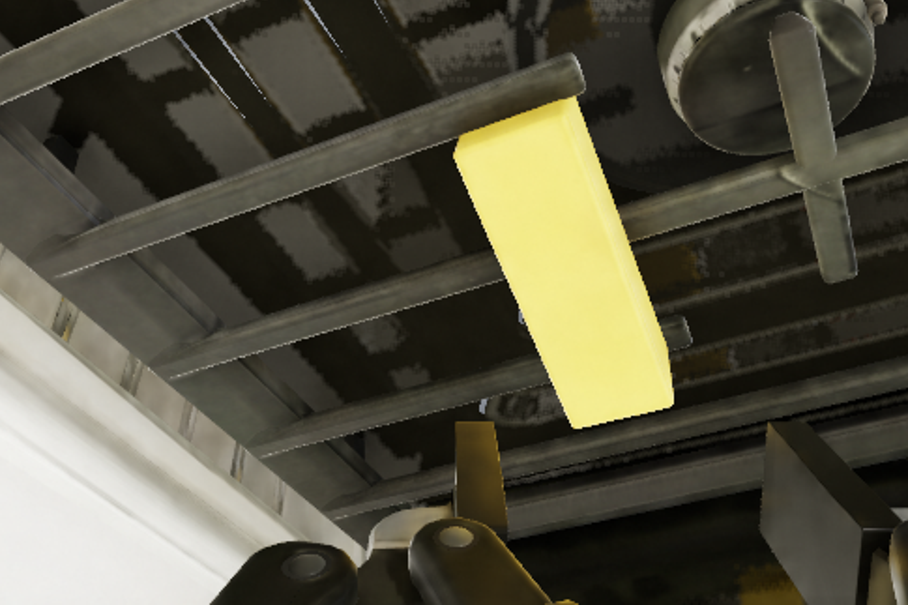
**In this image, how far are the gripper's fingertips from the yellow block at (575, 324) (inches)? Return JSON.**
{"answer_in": 2.2}

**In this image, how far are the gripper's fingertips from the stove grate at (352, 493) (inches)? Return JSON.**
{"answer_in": 7.6}

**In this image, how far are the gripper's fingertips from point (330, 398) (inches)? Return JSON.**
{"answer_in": 7.8}

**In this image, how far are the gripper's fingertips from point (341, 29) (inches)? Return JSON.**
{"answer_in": 5.6}

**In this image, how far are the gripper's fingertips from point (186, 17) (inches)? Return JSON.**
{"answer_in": 4.9}

